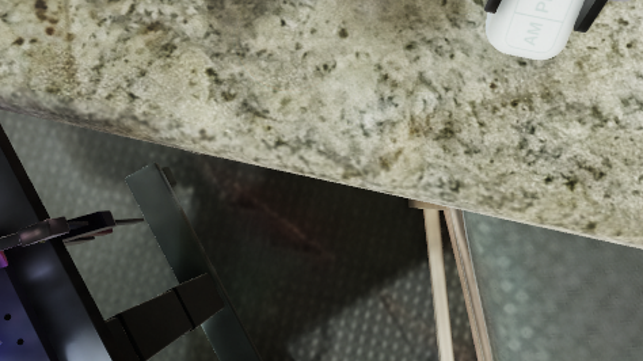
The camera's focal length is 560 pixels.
- Depth to the spot at pixel (353, 72), please. (in feet)
- 1.1 ft from the camera.
- Which is further off, the spot at pixel (217, 97) or the spot at pixel (376, 303)?
- The spot at pixel (376, 303) lies farther out.
- How far is the spot at pixel (86, 249) from where the picture was taken in feet?
- 4.4 ft, roughly.
